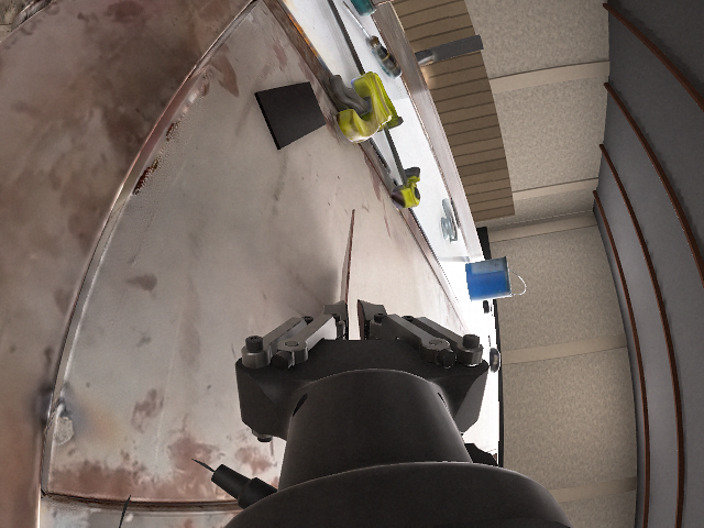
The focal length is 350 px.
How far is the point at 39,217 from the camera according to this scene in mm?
101

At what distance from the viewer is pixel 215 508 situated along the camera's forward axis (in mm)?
161

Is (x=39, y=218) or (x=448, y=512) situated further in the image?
(x=39, y=218)

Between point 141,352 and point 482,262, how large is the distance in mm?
1297

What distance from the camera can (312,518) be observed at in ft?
0.113

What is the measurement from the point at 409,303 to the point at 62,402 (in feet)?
1.652

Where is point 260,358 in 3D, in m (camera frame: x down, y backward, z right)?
(0.032, -0.112, -0.031)

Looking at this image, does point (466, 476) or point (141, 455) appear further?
point (141, 455)

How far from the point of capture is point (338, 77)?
37.2 centimetres

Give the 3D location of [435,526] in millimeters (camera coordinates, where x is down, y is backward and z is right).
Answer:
(30, -31, 9)

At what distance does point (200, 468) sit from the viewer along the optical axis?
0.155 metres

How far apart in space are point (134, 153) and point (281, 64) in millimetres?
201

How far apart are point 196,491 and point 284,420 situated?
109mm

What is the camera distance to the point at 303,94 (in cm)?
31.6

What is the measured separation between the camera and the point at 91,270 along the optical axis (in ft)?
0.421

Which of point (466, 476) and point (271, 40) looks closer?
point (466, 476)

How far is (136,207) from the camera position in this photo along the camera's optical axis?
0.485 feet
